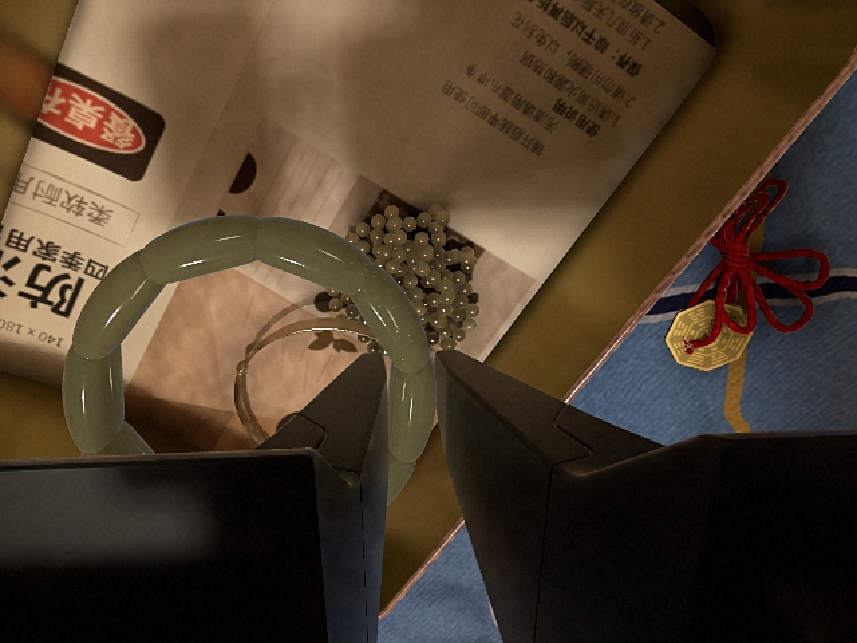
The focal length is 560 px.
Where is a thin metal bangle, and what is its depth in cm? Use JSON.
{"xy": [307, 323], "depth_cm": 16.8}
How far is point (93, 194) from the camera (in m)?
0.163
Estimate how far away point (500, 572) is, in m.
0.075
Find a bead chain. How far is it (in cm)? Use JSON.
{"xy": [425, 255], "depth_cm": 16.2}
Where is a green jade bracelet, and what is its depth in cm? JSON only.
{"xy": [90, 377], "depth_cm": 9.4}
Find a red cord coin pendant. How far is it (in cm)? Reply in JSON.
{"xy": [694, 339], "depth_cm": 18.4}
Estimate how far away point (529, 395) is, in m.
0.078
